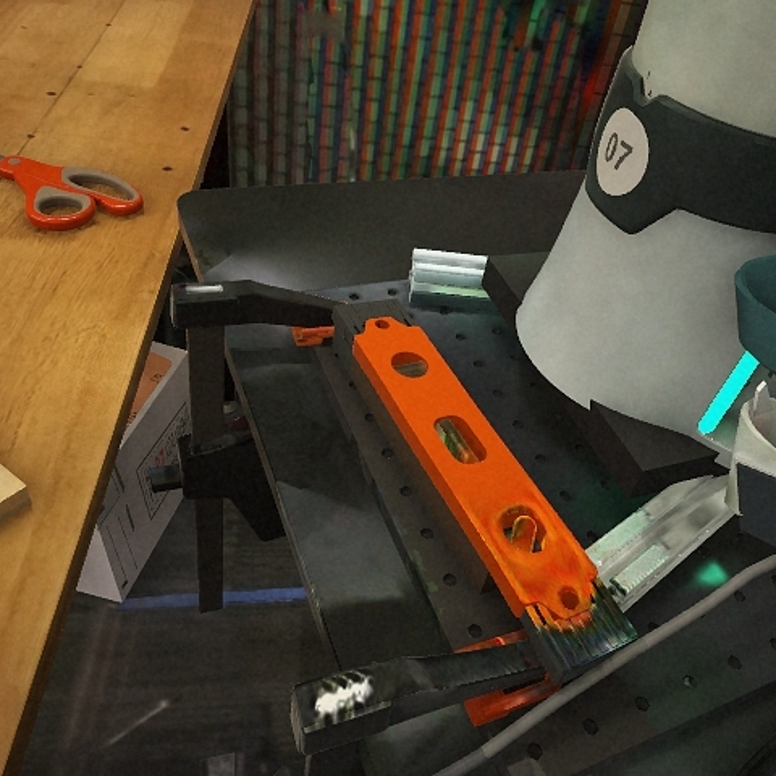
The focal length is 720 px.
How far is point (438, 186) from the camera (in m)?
0.59
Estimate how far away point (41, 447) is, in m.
0.39
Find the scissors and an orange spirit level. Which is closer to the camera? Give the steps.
Scissors: pixel (65, 191), depth ≈ 54.8 cm
Orange spirit level: pixel (505, 508), depth ≈ 30.7 cm
Depths: 30.7 < 54.8
Closer to the camera: orange spirit level
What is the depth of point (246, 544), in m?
1.36
